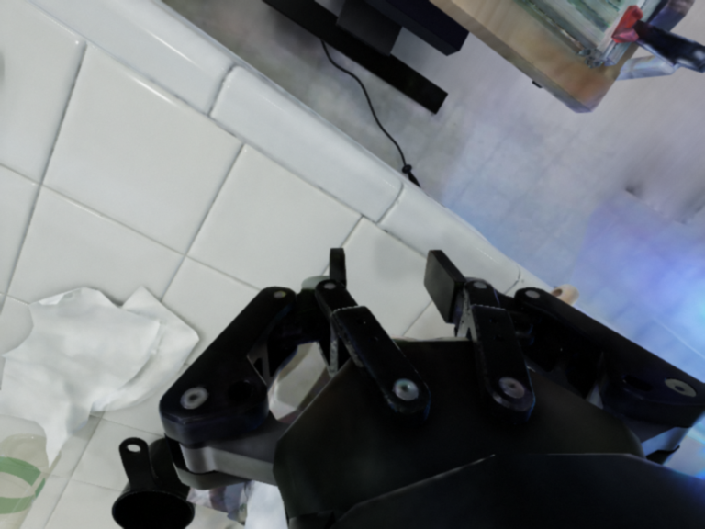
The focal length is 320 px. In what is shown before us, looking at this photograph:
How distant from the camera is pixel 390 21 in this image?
0.887 m

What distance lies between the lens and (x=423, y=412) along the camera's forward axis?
0.229ft

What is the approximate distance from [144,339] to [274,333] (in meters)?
0.244

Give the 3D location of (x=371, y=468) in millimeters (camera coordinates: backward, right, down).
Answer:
(-63, 4, 40)

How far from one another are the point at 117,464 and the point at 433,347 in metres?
0.455

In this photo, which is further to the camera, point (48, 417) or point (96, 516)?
point (96, 516)

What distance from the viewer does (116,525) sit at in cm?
41.7

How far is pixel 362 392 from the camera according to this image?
80 millimetres

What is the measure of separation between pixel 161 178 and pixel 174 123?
0.044m

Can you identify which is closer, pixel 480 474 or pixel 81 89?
pixel 480 474

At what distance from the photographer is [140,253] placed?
27.1cm

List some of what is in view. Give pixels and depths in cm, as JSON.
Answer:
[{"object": "white crumpled tissue", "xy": [66, 345], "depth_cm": 28.7}]

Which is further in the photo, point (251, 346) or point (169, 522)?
point (169, 522)

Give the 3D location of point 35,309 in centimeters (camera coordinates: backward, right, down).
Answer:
(-27.2, -27.2, 3.9)

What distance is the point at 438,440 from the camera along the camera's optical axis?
0.069m

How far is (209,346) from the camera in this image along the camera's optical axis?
0.089 metres

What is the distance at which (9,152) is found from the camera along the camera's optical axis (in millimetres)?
230

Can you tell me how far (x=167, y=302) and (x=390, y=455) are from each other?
289 mm
